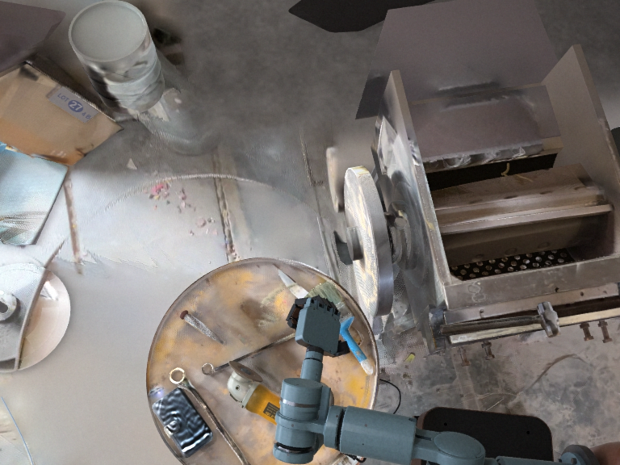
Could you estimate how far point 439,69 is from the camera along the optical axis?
2.071m

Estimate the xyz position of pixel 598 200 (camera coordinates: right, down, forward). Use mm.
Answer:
(863, -95, 1779)

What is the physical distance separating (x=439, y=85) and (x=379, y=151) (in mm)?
344

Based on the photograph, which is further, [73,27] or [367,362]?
[73,27]

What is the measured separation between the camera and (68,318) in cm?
252.8

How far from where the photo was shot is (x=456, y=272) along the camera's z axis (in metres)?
1.988

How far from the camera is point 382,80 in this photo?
80.71 inches

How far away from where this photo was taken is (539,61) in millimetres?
2092

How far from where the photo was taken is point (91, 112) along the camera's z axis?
2901mm

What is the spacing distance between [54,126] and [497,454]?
2.422 m

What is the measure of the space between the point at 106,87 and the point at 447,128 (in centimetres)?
161.8

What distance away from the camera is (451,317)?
1716mm

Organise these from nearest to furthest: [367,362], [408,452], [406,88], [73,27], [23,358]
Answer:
[408,452], [367,362], [406,88], [23,358], [73,27]

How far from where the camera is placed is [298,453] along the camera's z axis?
1.043m

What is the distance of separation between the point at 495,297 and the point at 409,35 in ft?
3.419

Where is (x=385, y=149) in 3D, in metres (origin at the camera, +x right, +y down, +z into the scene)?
(0.240, -0.263, 1.892)

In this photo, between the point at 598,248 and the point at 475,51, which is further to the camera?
the point at 475,51
